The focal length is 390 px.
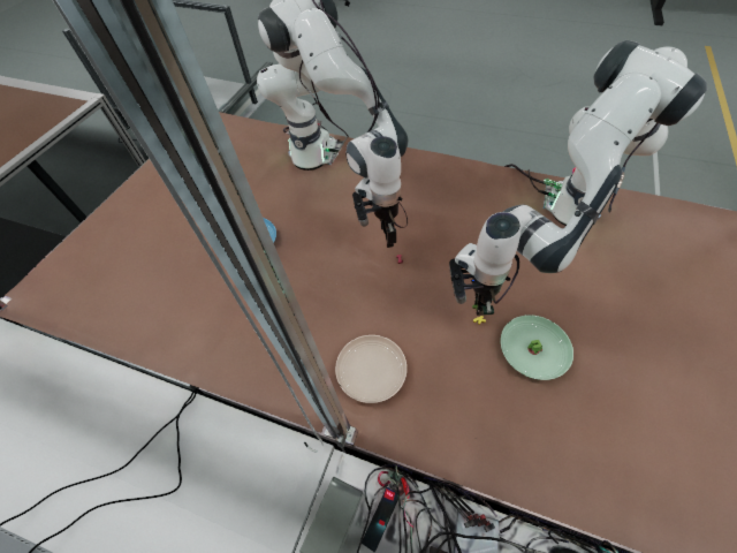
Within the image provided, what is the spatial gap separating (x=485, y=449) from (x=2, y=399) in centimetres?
134.7

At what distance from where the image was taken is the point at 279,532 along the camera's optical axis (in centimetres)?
90.4

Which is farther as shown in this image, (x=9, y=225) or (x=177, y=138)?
(x=9, y=225)

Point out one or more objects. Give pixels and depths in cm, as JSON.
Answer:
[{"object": "white plate", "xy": [375, 380], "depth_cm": 108.3}, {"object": "green plate", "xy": [522, 332], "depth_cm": 115.0}]

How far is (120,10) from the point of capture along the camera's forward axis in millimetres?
198

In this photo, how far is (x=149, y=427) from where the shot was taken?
3.464 feet

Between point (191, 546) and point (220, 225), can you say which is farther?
point (191, 546)

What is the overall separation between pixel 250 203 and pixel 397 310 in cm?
90.9

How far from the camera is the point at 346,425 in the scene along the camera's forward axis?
0.962 m

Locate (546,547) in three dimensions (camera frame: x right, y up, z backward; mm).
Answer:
(398, -606, -863)

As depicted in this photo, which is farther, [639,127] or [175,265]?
[175,265]

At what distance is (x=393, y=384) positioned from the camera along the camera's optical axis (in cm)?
107.7

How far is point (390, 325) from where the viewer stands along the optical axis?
3.896 ft

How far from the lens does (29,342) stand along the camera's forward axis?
1223 mm

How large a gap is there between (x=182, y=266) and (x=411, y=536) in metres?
1.079

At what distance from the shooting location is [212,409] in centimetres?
107.7

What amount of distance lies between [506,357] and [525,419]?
166 millimetres

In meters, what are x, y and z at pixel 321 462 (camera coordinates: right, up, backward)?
(-0.117, -0.471, -0.986)
